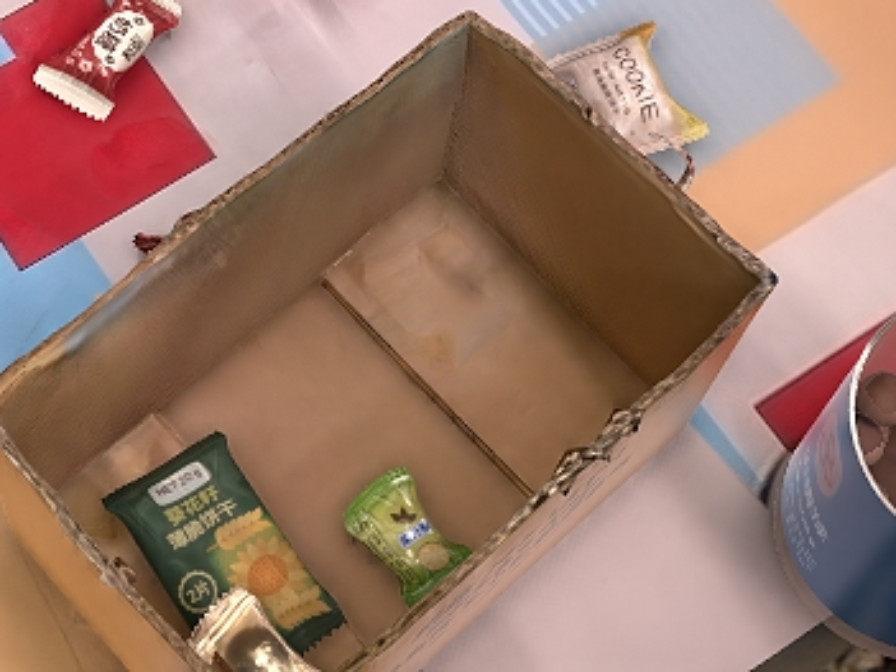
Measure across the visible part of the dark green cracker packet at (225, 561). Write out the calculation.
Physical size ≈ 4.9 cm
Opposite edges: (171, 598), (277, 526)
Size in pixels = sqrt((277 - 171)^2 + (598 - 526)^2) = 128 px
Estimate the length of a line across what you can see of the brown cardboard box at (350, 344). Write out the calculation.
Physical size ≈ 18.6 cm
Opposite edges: (225, 191), (533, 566)
Size in pixels = sqrt((533 - 225)^2 + (566 - 191)^2) = 485 px
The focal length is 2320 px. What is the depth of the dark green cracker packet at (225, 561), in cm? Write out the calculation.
Depth = focal length * physical size / size in pixels = 2320 * 4.9 / 128 = 88.8 cm
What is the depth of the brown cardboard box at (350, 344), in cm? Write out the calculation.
Depth = focal length * physical size / size in pixels = 2320 * 18.6 / 485 = 89.0 cm
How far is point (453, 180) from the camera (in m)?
0.965
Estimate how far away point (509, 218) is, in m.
0.942
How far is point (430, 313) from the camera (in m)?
0.943
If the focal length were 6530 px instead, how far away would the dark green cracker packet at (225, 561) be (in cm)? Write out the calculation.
Depth = focal length * physical size / size in pixels = 6530 * 4.9 / 128 = 250.0 cm
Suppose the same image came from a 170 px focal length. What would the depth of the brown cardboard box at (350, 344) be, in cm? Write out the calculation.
Depth = focal length * physical size / size in pixels = 170 * 18.6 / 485 = 6.5 cm
